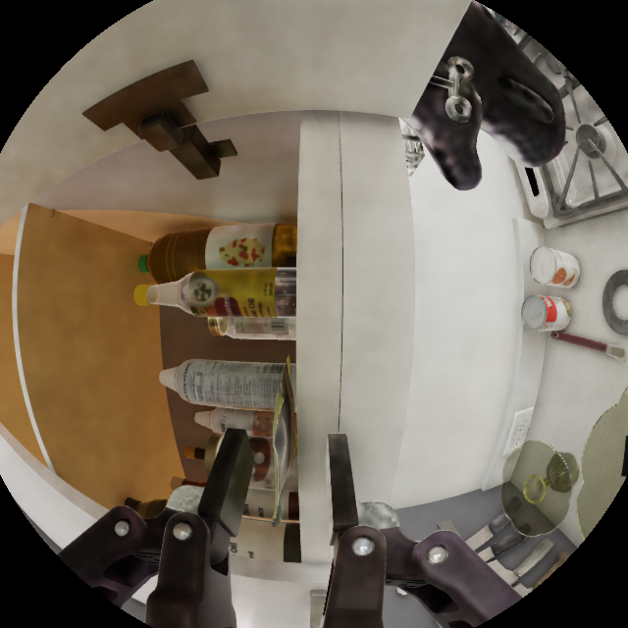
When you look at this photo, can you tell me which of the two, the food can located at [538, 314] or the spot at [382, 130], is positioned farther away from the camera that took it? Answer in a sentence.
Depth comparison of the food can located at [538, 314] and the spot at [382, 130]: the farther is the food can located at [538, 314].

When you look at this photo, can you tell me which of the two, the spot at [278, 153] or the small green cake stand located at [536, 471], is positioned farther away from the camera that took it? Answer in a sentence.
Depth comparison of the spot at [278, 153] and the small green cake stand located at [536, 471]: the farther is the small green cake stand located at [536, 471].

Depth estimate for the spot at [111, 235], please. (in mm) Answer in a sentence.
In this image, the depth of the spot at [111, 235] is roughly 248 millimetres.

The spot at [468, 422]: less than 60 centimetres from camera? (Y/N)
Y.

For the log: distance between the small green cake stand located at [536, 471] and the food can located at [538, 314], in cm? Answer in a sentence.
The real-world distance between the small green cake stand located at [536, 471] and the food can located at [538, 314] is approximately 31.2 centimetres.

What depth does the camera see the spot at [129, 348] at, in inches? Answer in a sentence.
The spot at [129, 348] has a depth from the camera of 11.8 inches.

